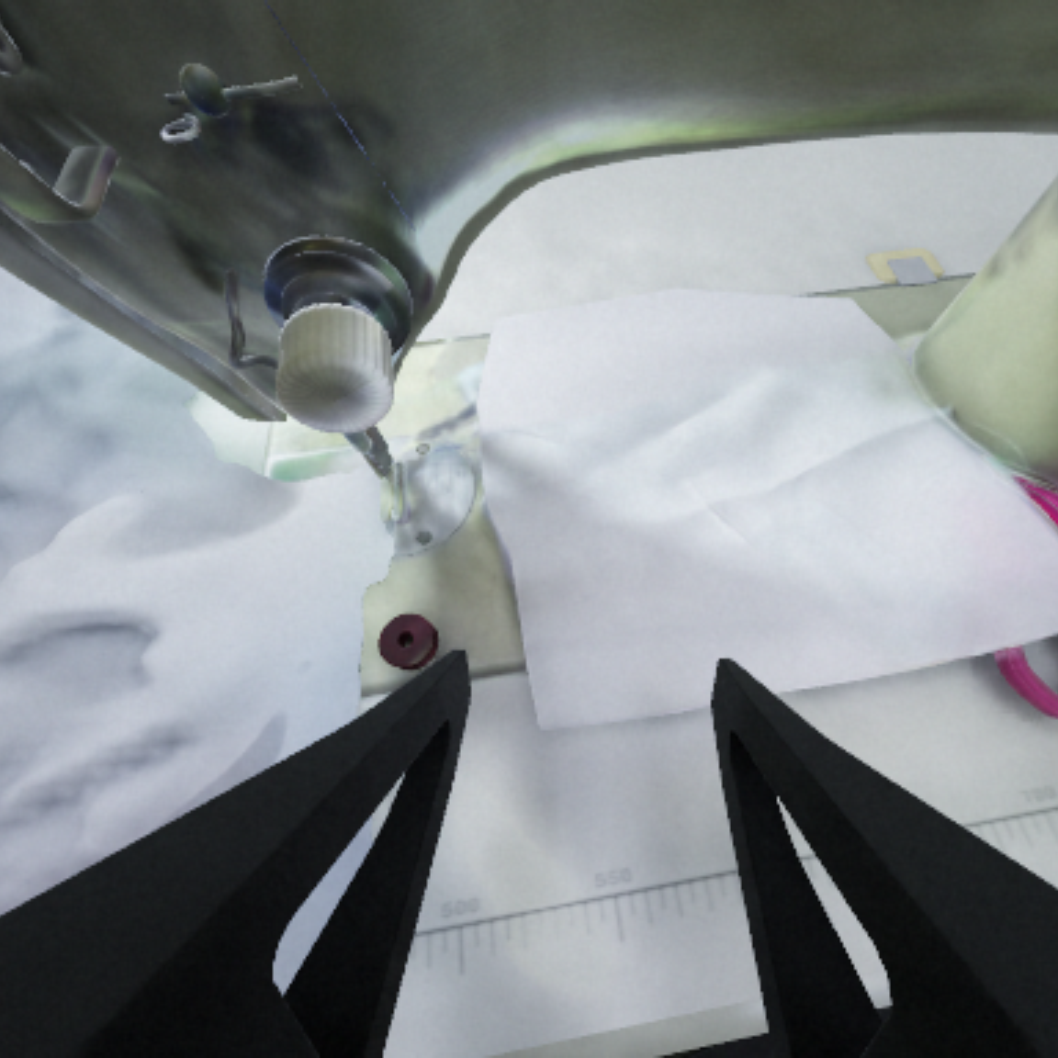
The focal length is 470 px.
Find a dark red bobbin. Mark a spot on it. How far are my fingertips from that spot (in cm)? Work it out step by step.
Where the fingertips would meet: pixel (590, 677), depth ≈ 10.6 cm
Dark red bobbin: pixel (398, 635), depth ≈ 18.1 cm
Ahead = object depth - fingertip depth = 18.1 - 10.6 = 7.5 cm
Right of the fingertips ≈ -7.3 cm
Down from the fingertips ≈ 0.8 cm
Distance = √(ahead² + right² + down²) = √(7.5² + (-7.3)² + 0.8²) = 10.5 cm
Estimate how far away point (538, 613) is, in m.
0.190
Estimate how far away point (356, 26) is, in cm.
6.4
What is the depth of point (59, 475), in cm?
19.2
